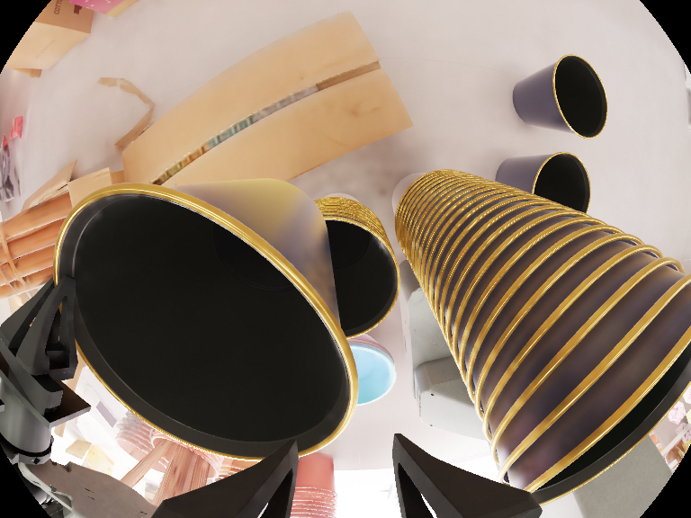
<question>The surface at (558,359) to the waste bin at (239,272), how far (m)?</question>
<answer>0.417</answer>
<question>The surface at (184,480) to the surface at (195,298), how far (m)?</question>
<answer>0.925</answer>
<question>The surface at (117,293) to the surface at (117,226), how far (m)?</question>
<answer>0.081</answer>
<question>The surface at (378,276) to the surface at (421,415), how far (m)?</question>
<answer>0.521</answer>
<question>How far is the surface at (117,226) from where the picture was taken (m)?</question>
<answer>0.160</answer>
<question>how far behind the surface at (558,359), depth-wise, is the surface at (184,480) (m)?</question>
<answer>0.521</answer>
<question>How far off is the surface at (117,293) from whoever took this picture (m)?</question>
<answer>0.196</answer>
